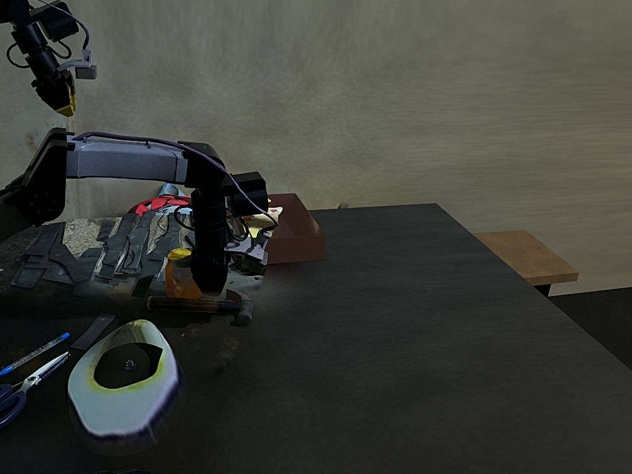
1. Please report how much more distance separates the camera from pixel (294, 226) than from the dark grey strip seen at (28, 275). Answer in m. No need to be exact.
Along the viewing axis, pixel (294, 226) lies beyond the dark grey strip seen at (28, 275) by 0.3 m.
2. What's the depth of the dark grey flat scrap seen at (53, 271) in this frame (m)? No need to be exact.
The z-distance from the camera to the dark grey flat scrap seen at (53, 271) is 1.3 m.
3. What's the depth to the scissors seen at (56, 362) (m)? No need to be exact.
The scissors seen at (56, 362) have a depth from the camera of 1.0 m.
